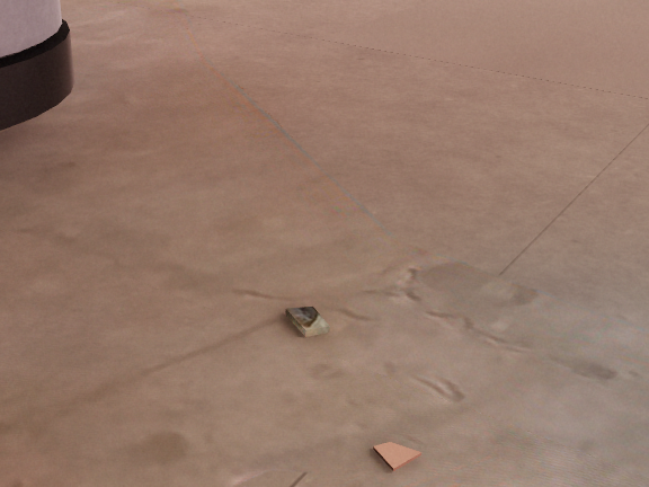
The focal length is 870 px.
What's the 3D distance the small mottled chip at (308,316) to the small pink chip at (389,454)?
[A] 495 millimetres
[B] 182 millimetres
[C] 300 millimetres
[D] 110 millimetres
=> [D]
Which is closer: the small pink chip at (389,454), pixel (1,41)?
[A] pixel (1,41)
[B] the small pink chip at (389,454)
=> [B]
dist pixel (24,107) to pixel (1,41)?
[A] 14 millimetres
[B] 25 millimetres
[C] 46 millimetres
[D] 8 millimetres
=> [C]
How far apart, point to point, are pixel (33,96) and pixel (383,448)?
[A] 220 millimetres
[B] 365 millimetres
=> [B]
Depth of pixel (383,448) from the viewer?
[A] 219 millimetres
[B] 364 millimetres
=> [B]
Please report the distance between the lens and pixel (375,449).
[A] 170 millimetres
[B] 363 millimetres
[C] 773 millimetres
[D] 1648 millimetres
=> [B]
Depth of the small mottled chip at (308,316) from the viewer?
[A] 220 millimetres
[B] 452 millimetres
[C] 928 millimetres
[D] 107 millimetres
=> [B]
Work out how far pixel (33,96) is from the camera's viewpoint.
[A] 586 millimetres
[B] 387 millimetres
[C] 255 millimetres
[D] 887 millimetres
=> [A]
